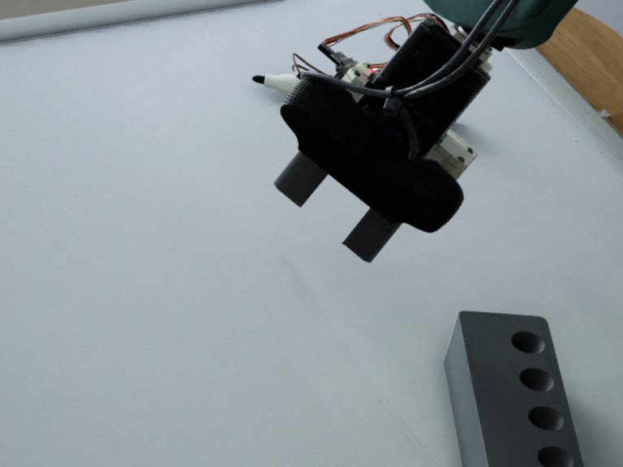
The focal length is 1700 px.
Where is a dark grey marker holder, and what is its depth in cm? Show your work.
Pixel: (522, 430)
Opposite edges: (451, 401), (562, 381)
Span in the image = √((562 − 451)² + (401 − 381)²) = 113 px
Physical span ≈ 5.8 cm
Distance from the camera = focal length × physical span / span in the image = 1700 × 5.8 / 113 = 87.3 cm
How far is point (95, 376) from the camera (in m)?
0.840
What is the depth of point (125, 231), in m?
0.927
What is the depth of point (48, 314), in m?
0.868
